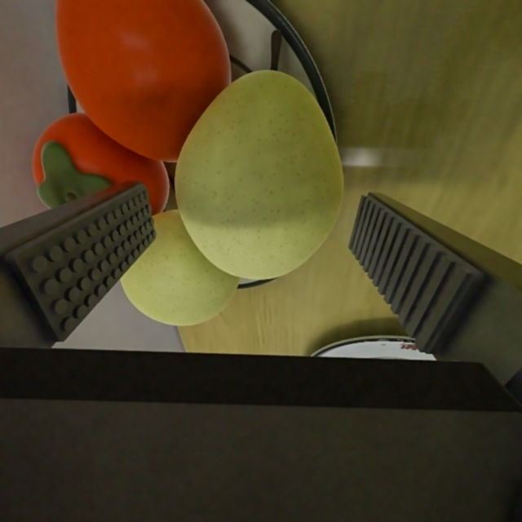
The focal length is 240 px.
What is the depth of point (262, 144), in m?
0.07
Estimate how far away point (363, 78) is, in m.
0.11
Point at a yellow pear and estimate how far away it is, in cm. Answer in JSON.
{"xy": [255, 145], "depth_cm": 7.5}
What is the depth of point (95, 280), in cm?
6.2
